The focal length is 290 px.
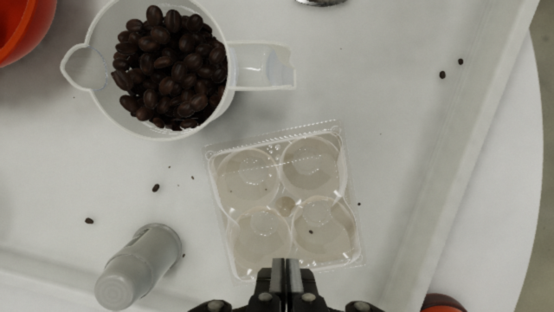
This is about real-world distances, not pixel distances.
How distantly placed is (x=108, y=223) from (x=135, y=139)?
0.081 metres

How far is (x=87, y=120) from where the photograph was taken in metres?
0.249

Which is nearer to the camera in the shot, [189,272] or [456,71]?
[456,71]

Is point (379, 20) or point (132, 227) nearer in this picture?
point (379, 20)

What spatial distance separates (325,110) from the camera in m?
0.246

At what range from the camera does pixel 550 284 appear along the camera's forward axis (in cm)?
103.7

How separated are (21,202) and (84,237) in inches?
2.51

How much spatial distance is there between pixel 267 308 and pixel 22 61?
287 mm

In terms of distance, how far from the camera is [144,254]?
8.46 inches

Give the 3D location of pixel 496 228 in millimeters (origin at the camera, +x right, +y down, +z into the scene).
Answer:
(201, 66, 264)

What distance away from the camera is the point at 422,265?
0.777 feet

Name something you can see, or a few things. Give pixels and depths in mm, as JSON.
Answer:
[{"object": "grey container", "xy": [157, 257], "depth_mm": 223}]

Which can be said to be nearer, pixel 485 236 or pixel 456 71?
pixel 456 71

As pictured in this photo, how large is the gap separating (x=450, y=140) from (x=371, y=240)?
109 mm

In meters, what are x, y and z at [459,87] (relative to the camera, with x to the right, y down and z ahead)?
(0.152, -0.057, 0.240)

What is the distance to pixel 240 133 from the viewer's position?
0.249 meters

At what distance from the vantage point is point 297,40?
0.783 ft

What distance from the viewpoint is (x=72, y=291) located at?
0.242 m
